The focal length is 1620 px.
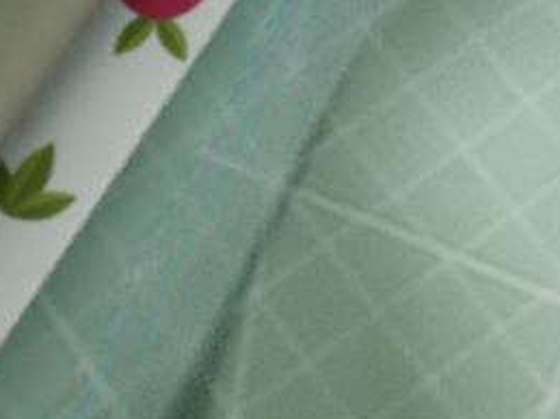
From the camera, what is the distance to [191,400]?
0.233m

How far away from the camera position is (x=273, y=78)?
247mm

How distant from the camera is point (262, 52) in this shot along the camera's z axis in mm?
248

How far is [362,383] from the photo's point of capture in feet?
0.764

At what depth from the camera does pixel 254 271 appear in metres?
0.238

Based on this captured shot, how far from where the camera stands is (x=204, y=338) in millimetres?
236

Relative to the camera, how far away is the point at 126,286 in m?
0.239

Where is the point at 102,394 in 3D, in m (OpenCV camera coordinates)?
(-0.025, 0.026, 0.234)

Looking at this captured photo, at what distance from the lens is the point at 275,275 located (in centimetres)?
23.8

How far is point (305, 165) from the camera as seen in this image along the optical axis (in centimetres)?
24.3

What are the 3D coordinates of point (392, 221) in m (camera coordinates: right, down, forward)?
(0.017, 0.002, 0.240)
